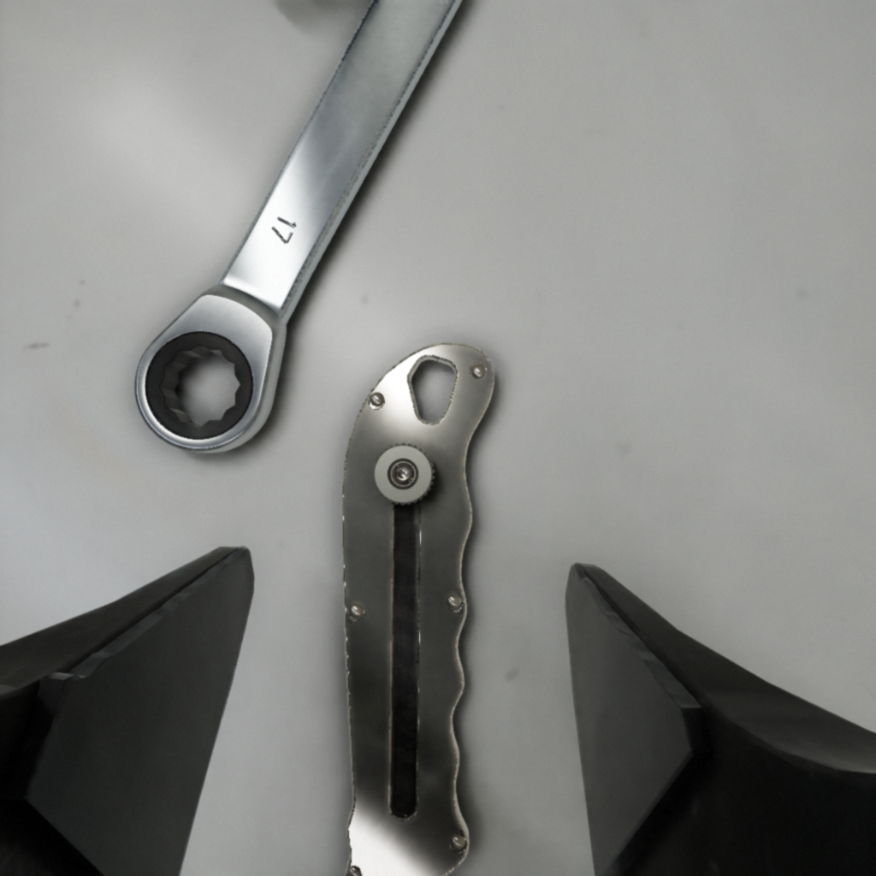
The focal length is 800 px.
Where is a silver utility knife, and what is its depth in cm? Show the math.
Location: (399, 593)
Edges: (344, 605), (467, 612)
Size in the image = √((467 − 344)² + (612 − 605)²) = 123 px
Real size ≈ 3.0 cm
Distance = focal length × real size ÷ size in the image = 800 × 3.0 ÷ 123 = 19.5 cm
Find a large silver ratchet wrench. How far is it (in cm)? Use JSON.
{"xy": [305, 196], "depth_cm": 19.6}
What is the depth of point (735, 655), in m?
0.200
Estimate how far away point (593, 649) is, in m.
0.125
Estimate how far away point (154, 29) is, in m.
0.208
